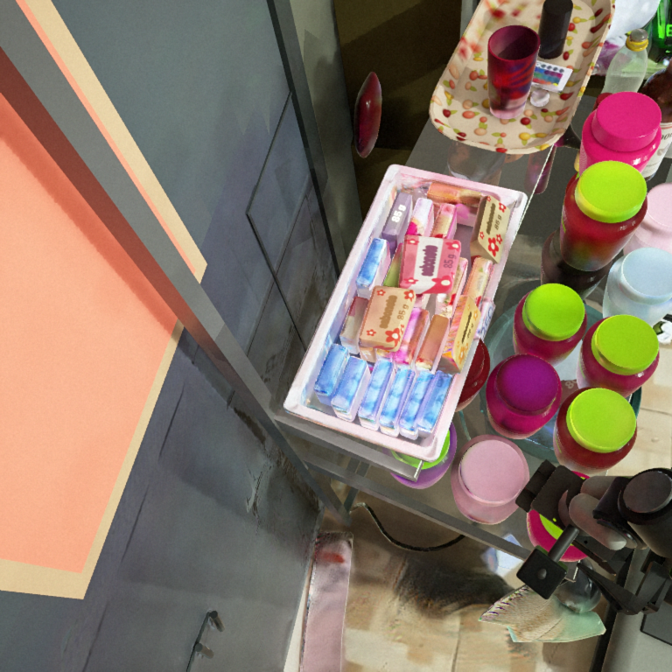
<question>Where along the depth axis is the surface at (150, 20), counting from the camera?
A. 56.5 cm B. 15.1 cm C. 29.2 cm D. 7.8 cm</question>
<answer>A</answer>
<question>Where along the depth axis is the surface at (304, 265), counting from the camera?
A. 63.9 cm B. 115.4 cm</question>
<answer>B</answer>
<question>Where along the depth axis is the surface at (233, 487), counting from the camera?
A. 97.1 cm B. 54.0 cm C. 174.6 cm</question>
<answer>A</answer>
<question>Where along the depth axis is the surface at (362, 329), counting from the camera?
A. 79.8 cm B. 44.2 cm</question>
<answer>A</answer>
<question>Where along the depth axis is the surface at (402, 159), counting from the camera?
A. 167.4 cm B. 53.4 cm C. 30.2 cm D. 94.6 cm</question>
<answer>A</answer>
<question>Where along the depth axis is the surface at (406, 101), counting from the camera?
A. 150.2 cm B. 103.2 cm</question>
<answer>A</answer>
<question>Looking at this photo, what's the depth of the surface at (429, 291)?
A. 58.0 cm B. 81.8 cm</question>
<answer>B</answer>
<question>How far apart are the surface at (362, 329) and the surface at (406, 101) in real space, point to point?
A. 44.6 cm B. 370.8 cm C. 90.4 cm D. 183.1 cm</question>
<answer>C</answer>
